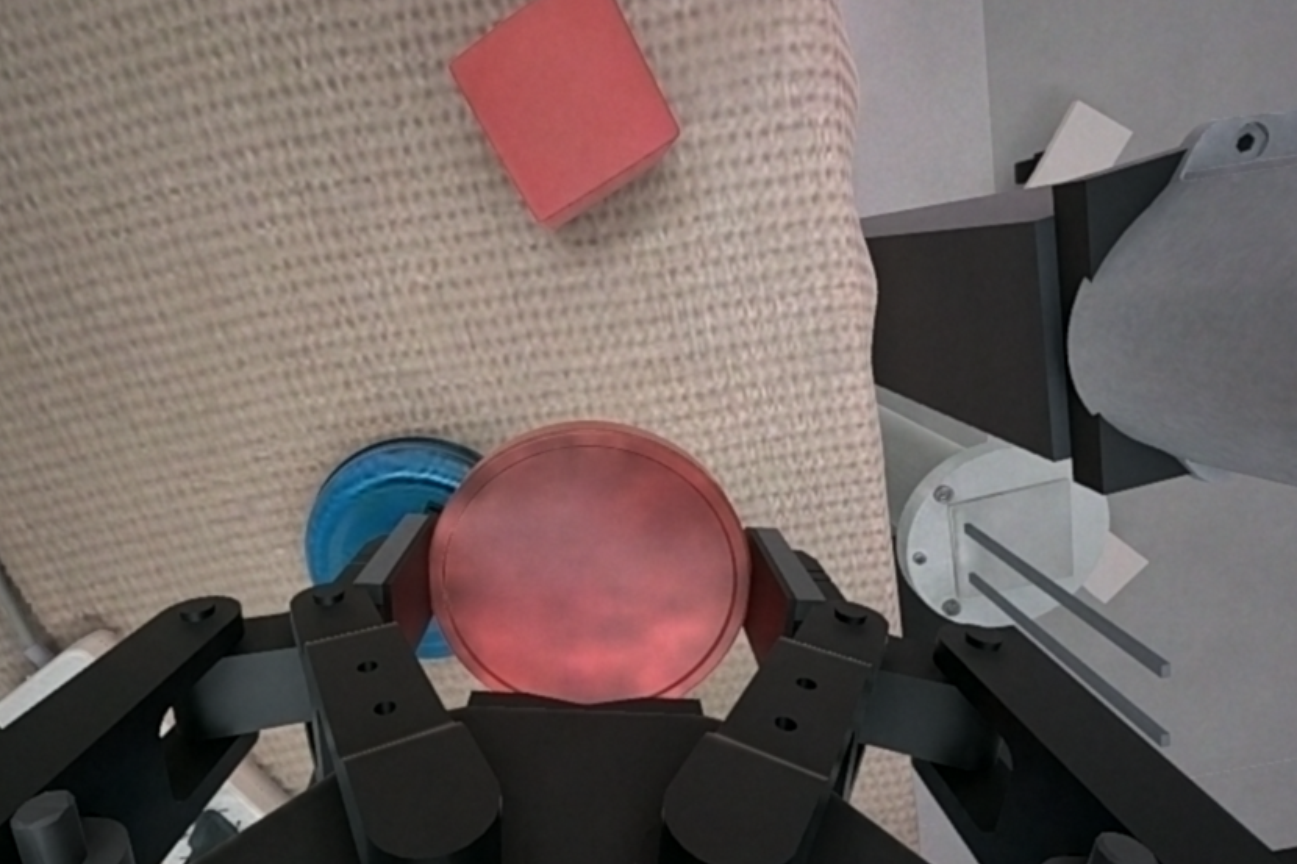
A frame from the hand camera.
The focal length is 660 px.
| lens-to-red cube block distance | 0.27 meters. |
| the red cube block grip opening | 0.07 meters. |
